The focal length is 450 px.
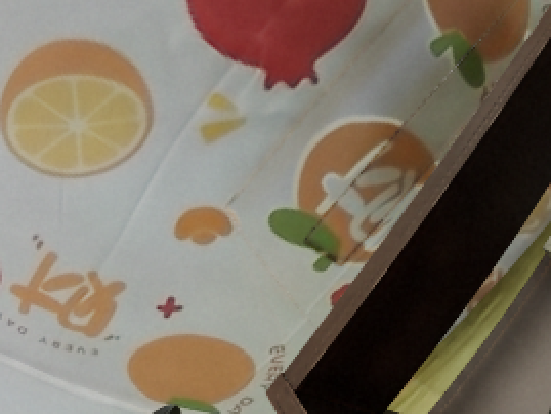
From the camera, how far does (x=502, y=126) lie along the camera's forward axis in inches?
6.89

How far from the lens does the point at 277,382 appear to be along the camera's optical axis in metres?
0.191

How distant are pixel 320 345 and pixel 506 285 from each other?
43.6 cm

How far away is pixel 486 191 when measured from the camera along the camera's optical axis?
18.4cm

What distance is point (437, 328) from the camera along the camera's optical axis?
0.663 ft

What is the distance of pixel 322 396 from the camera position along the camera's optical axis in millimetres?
189

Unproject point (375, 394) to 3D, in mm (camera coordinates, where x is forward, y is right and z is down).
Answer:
(202, 46, 90)

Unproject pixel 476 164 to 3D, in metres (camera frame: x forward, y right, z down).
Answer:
(0.177, 0.084, -0.018)

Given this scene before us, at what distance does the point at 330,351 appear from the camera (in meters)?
0.181

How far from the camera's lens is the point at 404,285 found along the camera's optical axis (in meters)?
0.184

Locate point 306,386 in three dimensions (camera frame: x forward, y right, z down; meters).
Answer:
(0.183, 0.011, 0.076)

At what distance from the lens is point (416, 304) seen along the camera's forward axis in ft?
0.626

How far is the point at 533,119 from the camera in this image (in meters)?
0.181
